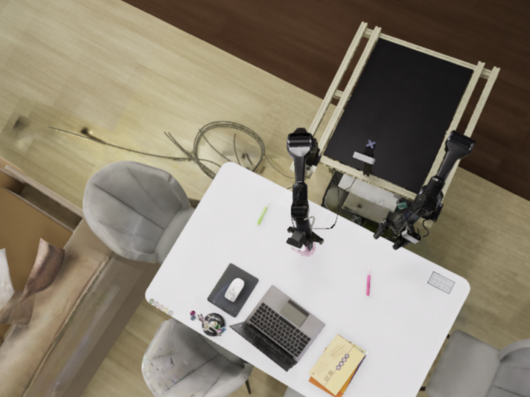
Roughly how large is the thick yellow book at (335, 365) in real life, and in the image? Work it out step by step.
Actual size ~ 20.5 cm
Endpoints: (321, 384), (351, 344)
Apparent size = sqrt((351 - 321)**2 + (384 - 344)**2) = 50 px
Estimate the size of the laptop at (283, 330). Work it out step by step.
Actual size ~ 29.4 cm
Endpoints: (254, 307), (307, 349)
Apparent size = sqrt((307 - 254)**2 + (349 - 307)**2) = 68 px
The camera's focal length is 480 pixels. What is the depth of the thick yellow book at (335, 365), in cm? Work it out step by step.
Distance from the camera = focal length * actual size / apparent size = 480 * 20.5 / 50 = 196.8 cm
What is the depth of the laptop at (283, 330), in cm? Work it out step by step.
Distance from the camera = focal length * actual size / apparent size = 480 * 29.4 / 68 = 207.5 cm
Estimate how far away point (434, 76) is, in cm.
228.1
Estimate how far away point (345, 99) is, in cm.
228.3
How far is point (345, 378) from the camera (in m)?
1.96
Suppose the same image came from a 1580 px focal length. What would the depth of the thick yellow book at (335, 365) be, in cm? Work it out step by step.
Distance from the camera = focal length * actual size / apparent size = 1580 * 20.5 / 50 = 647.8 cm
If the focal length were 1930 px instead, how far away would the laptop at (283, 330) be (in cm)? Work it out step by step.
Distance from the camera = focal length * actual size / apparent size = 1930 * 29.4 / 68 = 834.4 cm
